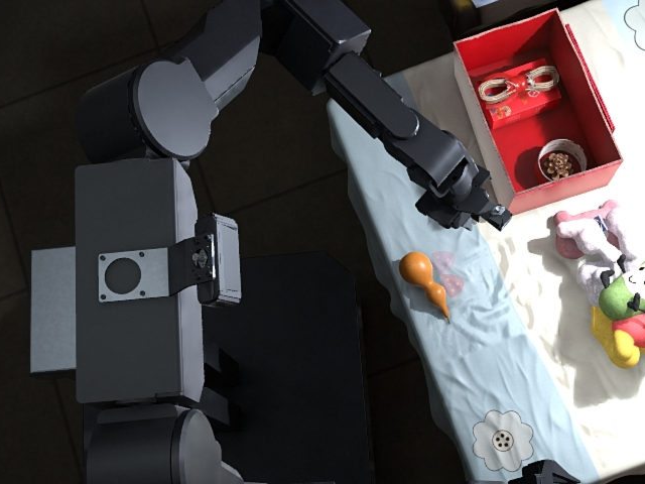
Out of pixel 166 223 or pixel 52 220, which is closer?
pixel 166 223

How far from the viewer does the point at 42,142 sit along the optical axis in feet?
8.42

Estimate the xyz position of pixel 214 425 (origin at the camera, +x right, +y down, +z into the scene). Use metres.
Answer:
(-0.209, 0.353, 1.918)

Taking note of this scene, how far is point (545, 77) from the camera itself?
5.482 feet

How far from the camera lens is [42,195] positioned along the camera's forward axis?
2528 millimetres

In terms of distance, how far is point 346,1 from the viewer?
259.1cm

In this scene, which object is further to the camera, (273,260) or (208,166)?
(208,166)

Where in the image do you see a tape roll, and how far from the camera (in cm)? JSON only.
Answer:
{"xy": [541, 176], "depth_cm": 163.1}

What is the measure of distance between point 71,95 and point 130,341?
1.70 metres

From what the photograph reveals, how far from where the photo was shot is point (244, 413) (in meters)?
2.09

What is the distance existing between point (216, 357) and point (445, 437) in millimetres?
668

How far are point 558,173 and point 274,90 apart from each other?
3.542ft

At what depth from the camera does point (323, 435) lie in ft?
6.78

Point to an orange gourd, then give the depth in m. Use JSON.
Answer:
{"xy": [421, 271], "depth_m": 1.599}

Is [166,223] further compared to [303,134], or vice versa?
[303,134]

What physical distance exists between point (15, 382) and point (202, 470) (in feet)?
4.92

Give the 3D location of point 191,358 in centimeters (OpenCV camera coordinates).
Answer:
(-14.1, 12.6, 107.4)

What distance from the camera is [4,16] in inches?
105.32

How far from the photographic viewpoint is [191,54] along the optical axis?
1217 mm
